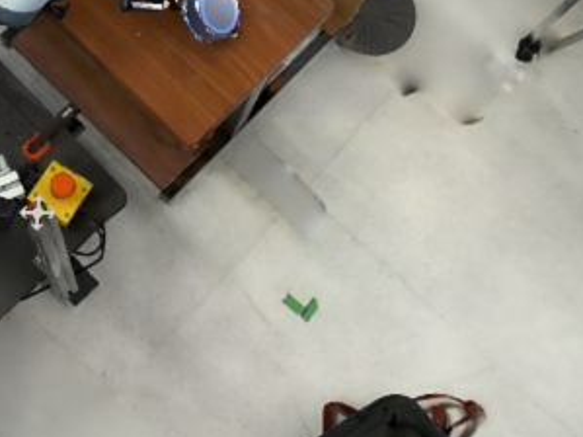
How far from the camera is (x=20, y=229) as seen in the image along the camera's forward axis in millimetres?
1734

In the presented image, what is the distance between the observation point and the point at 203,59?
178.8 cm

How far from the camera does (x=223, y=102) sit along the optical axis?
1780mm

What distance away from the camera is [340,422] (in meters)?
2.426

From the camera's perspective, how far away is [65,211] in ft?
5.559

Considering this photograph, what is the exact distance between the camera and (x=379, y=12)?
266.2 cm

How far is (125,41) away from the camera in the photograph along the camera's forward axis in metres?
1.772

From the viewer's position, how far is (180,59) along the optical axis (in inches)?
70.15
